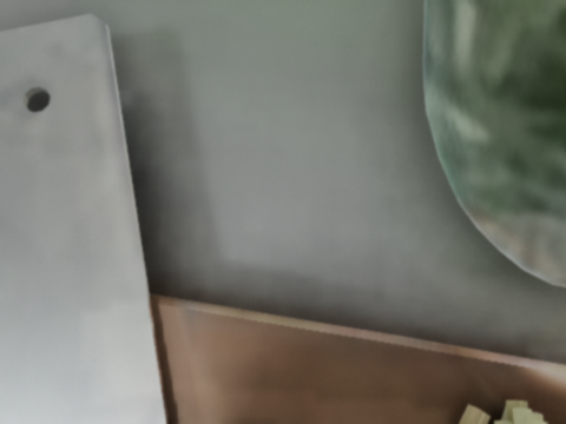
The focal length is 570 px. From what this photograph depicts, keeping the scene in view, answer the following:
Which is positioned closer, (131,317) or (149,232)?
(131,317)

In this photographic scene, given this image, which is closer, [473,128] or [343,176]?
[473,128]

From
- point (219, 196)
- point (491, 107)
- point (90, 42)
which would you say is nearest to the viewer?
point (491, 107)

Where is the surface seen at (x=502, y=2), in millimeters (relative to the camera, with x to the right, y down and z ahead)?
(38, -36, 99)

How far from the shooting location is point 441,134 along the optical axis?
0.120 m

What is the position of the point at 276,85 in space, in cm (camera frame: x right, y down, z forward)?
(-0.2, -3.4, 15.5)

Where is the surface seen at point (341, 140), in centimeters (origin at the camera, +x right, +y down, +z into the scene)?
(1.5, -1.9, 15.2)

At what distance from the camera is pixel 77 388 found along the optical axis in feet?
0.358

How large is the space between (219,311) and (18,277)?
0.134ft

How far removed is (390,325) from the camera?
0.142 meters

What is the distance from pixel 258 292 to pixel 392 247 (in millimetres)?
36

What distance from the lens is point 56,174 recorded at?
0.391 ft

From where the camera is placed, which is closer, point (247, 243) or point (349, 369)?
point (349, 369)

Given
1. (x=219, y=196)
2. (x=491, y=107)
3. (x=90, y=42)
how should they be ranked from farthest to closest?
(x=219, y=196) → (x=90, y=42) → (x=491, y=107)

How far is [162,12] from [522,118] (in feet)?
0.337

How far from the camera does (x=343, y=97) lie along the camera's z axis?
15.4 cm

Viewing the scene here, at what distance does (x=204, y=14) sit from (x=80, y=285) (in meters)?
0.085

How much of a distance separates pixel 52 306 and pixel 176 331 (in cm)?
2.5

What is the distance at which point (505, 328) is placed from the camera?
0.466 feet

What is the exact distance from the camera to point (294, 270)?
0.144 meters

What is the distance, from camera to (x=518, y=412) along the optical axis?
0.105 meters

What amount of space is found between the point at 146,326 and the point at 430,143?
87mm

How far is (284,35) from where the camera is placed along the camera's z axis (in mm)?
158
